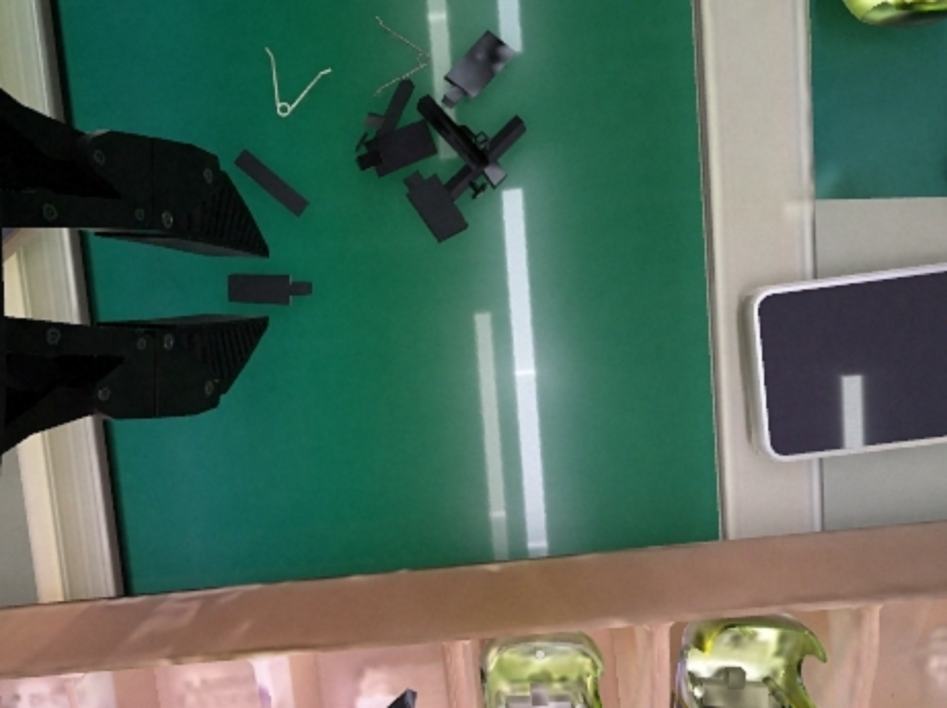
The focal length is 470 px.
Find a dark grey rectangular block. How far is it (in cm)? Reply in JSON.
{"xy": [280, 286], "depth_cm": 22.4}
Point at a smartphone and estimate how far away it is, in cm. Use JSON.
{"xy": [882, 370], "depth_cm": 20.6}
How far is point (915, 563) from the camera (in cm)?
19.1
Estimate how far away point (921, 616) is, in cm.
21.9
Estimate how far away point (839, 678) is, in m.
0.194
